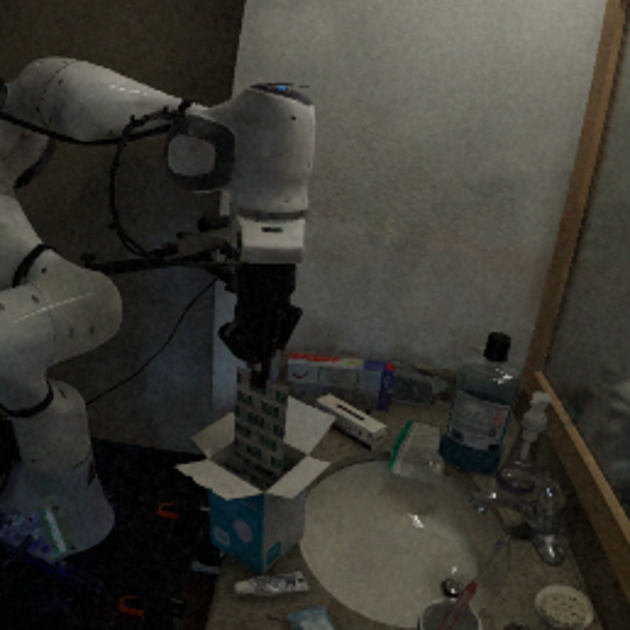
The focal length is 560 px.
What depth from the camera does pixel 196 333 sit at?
144.4 cm

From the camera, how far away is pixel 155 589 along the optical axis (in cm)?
75.6

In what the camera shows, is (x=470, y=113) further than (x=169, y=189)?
No

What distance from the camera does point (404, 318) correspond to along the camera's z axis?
3.985 ft

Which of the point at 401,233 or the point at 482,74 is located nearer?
the point at 482,74

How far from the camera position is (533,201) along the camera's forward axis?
43.12 inches

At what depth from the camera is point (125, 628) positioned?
2.187 feet

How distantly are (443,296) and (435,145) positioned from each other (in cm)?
32.7

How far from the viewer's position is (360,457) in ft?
3.374

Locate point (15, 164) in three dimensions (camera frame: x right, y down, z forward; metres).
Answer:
(-0.462, -0.233, 0.760)

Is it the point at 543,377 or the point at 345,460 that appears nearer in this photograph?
the point at 345,460

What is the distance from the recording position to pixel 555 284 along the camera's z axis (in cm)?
105.5

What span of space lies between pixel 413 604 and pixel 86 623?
52.8 cm

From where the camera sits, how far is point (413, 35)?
39.58 inches

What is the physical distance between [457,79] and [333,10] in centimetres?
28.4

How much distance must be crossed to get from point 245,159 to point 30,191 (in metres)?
1.049

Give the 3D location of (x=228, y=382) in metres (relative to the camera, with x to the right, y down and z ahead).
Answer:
(-0.206, 0.155, 1.308)
